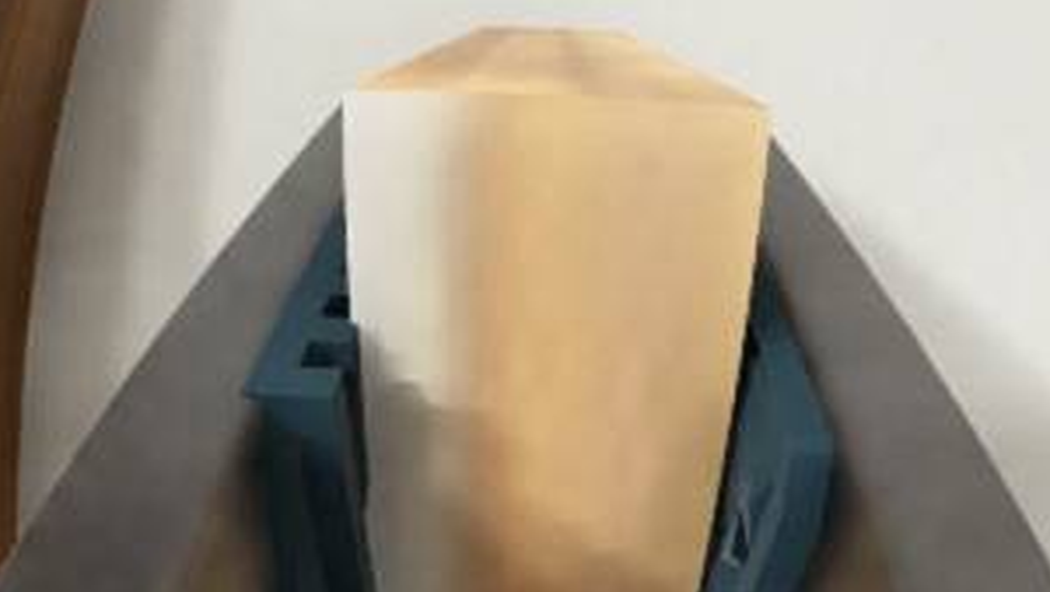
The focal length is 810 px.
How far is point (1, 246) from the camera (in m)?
0.10
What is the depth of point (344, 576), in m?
0.04
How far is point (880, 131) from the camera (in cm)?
11.4
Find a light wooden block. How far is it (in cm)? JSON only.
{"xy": [481, 281], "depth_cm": 3.6}
